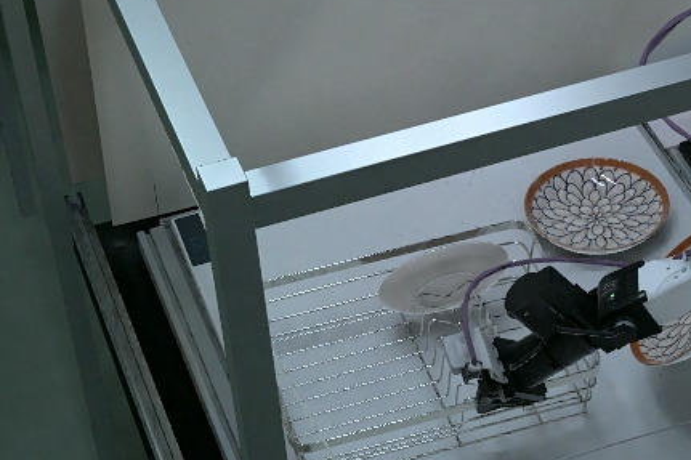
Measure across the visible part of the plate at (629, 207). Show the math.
Real size ≈ 20.4 cm
Opposite edges: (524, 205), (669, 205)
Size in the image = 669 - 524 = 145 px
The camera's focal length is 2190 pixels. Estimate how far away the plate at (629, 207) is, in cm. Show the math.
Depth = focal length * real size / size in the image = 2190 * 20.4 / 145 = 308.1 cm
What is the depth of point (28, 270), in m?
4.23
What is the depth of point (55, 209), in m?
3.18
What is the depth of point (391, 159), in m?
1.55
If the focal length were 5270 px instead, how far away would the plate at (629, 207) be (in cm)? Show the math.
Depth = focal length * real size / size in the image = 5270 * 20.4 / 145 = 741.4 cm
